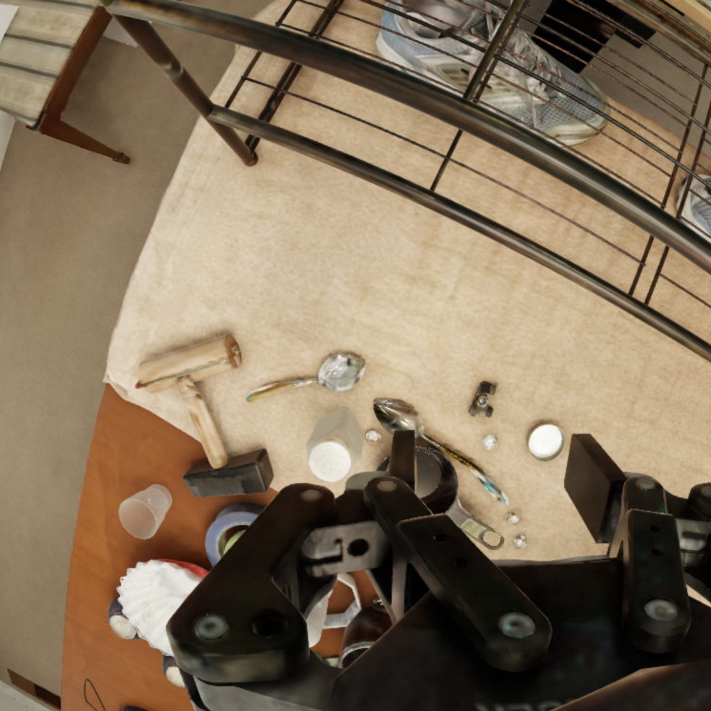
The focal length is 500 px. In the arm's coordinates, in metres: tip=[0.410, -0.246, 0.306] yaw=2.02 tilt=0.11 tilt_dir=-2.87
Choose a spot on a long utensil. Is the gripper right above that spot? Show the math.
Long utensil: pixel (331, 373)
Going straight down, the gripper lands at: (424, 343)
Offset right in the picture ≈ -0.099 m
Offset up in the picture ≈ -0.035 m
Picture right, in the arm's axes = (cos(yaw), sin(yaw)) = (cos(2.02), sin(2.02)) = (-0.434, 0.901)
Picture up, in the arm's axes = (-sin(yaw), cos(yaw)) = (-0.901, -0.434)
Move = offset right · picture right + offset up · picture up = -0.099 · (-0.434, 0.901) + (-0.035) · (-0.901, -0.434) = (0.075, -0.074) m
Target = tip + move = (0.410, -0.246) + (0.075, -0.074) = (0.485, -0.320) m
Distance to move = √(0.075² + (-0.074)²) = 0.105 m
Lined up (within 0.02 m)? 0.105 ≥ 0.02, so no
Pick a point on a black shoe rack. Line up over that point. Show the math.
Black shoe rack: pixel (546, 152)
Going straight down, the gripper lands at: (424, 343)
Offset right in the picture ≈ 0.030 m
Offset up in the picture ≈ 0.121 m
Picture right, in the arm's axes = (cos(yaw), sin(yaw)) = (cos(2.02), sin(2.02)) = (-0.434, 0.901)
Picture up, in the arm's axes = (-sin(yaw), cos(yaw)) = (-0.901, -0.434)
Move = offset right · picture right + offset up · picture up = 0.030 · (-0.434, 0.901) + 0.121 · (-0.901, -0.434) = (-0.122, -0.025) m
Target = tip + move = (0.410, -0.246) + (-0.122, -0.025) = (0.288, -0.271) m
Distance to move = √((-0.122)² + (-0.025)²) = 0.125 m
Lined up before the move (within 0.02 m)? 0.125 ≥ 0.02, so no
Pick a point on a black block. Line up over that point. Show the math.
Black block: pixel (254, 480)
Going straight down, the gripper lands at: (424, 343)
Offset right in the picture ≈ -0.179 m
Offset up in the picture ≈ -0.149 m
Picture right, in the arm's axes = (cos(yaw), sin(yaw)) = (cos(2.02), sin(2.02)) = (-0.434, 0.901)
Picture up, in the arm's axes = (-sin(yaw), cos(yaw)) = (-0.901, -0.434)
Move = offset right · picture right + offset up · picture up = -0.179 · (-0.434, 0.901) + (-0.149) · (-0.901, -0.434) = (0.212, -0.097) m
Target = tip + move = (0.410, -0.246) + (0.212, -0.097) = (0.622, -0.343) m
Distance to move = √(0.212² + (-0.097)²) = 0.233 m
Lined up before the move (within 0.02 m)? 0.233 ≥ 0.02, so no
